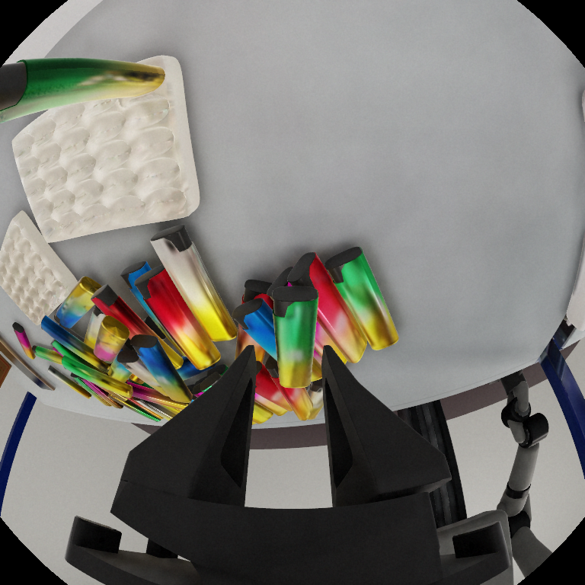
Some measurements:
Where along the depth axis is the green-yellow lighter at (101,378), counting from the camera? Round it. 18 centimeters.
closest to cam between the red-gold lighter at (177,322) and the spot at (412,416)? The red-gold lighter at (177,322).
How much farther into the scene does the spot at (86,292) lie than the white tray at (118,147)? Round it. 5 centimeters.
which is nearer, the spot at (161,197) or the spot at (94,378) The spot at (161,197).
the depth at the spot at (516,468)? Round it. 29 centimeters.
